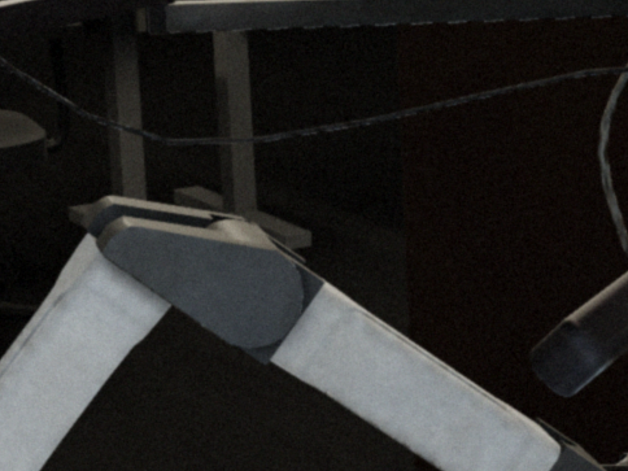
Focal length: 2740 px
How far is point (565,210) from me, looking through this camera in feet?

9.6 ft

How much more distant than point (270,319) is point (614,8) in feet?

1.4 ft

Camera-to-point (82,348) range in feet?

5.4 ft

I'd like the distance from the camera to point (275,264). Report lengths in feet.

5.4 ft

